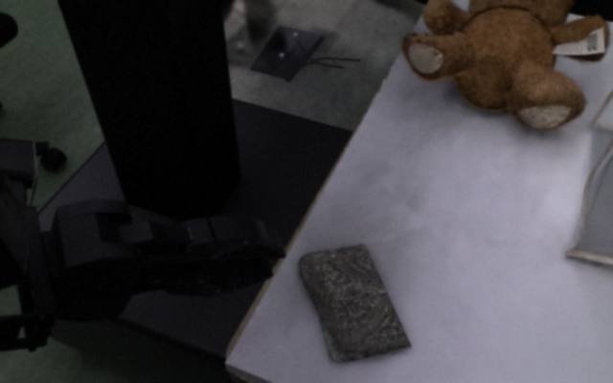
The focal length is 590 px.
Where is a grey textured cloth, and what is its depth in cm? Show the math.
Pixel: (341, 310)
Endpoints: (319, 316), (385, 290)
Apparent size = sqrt((385 - 319)**2 + (316 - 290)**2) = 71 px
True size ~ 7.8 cm
Distance from the camera = focal length * true size / apparent size = 590 * 7.8 / 71 = 64.8 cm
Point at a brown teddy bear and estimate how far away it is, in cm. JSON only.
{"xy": [510, 66], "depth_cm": 76.9}
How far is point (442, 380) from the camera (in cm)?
56.3
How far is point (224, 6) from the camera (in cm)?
217.2
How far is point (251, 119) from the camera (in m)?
1.262
